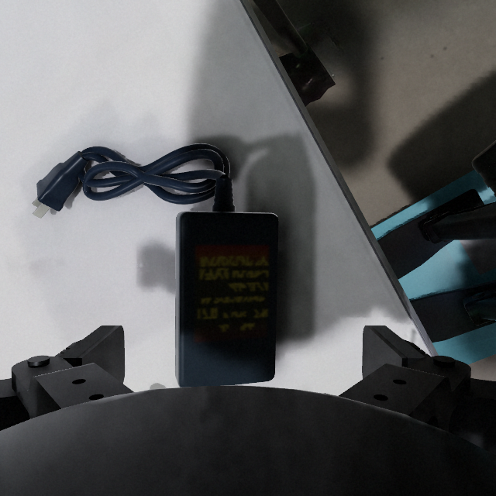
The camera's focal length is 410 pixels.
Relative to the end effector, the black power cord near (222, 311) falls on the left.
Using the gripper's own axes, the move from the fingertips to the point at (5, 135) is 18 cm to the left, 11 cm up and 17 cm forward.
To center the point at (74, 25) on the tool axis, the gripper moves 12 cm to the left and 18 cm up.
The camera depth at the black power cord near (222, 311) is 21 cm.
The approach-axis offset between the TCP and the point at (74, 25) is 14 cm.
